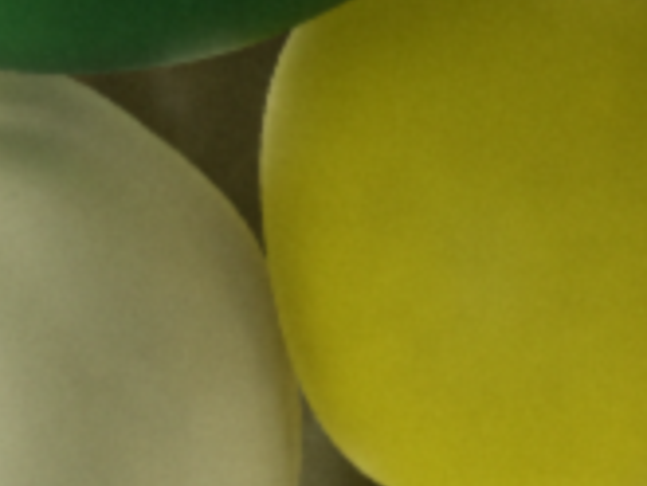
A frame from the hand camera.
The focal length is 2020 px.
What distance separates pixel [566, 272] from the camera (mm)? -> approx. 147 mm
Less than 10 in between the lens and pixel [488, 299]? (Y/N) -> Y
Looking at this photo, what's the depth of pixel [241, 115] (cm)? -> approx. 19.9 cm
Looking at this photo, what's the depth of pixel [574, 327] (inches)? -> approx. 5.8 in
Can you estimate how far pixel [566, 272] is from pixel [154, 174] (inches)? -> approx. 1.4 in
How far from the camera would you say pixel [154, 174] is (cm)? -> approx. 16.2 cm
